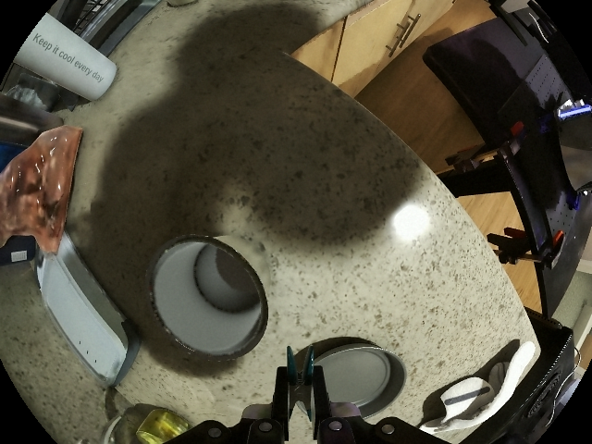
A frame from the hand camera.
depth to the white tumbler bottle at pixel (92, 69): 7 inches
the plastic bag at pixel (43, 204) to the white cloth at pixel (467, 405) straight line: 28 inches
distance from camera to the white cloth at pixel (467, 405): 7 inches
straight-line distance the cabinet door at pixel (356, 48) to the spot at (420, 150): 32 inches
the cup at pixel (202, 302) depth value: 9 inches
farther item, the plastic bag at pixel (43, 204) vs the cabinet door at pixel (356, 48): The cabinet door
